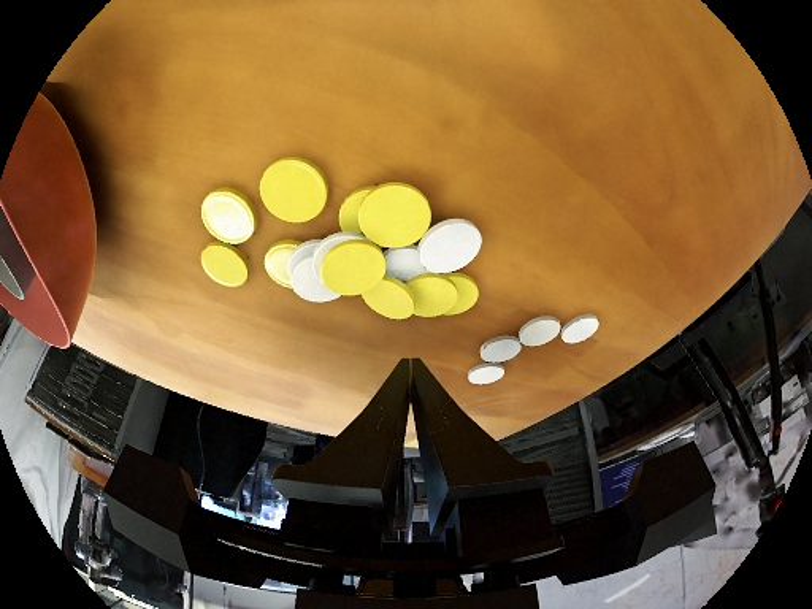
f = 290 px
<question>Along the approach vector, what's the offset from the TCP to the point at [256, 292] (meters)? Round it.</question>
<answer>around 0.03 m</answer>
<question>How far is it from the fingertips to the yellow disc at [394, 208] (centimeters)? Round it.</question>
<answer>around 7 cm</answer>
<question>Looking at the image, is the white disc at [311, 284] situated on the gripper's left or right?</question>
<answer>left</answer>
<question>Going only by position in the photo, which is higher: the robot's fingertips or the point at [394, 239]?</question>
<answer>the point at [394, 239]</answer>
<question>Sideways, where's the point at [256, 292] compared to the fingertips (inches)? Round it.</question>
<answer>left by 3 in</answer>
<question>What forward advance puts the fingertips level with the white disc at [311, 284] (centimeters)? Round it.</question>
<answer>around 2 cm</answer>
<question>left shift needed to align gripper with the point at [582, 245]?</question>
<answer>no</answer>
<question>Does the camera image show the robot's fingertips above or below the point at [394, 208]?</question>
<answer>below</answer>
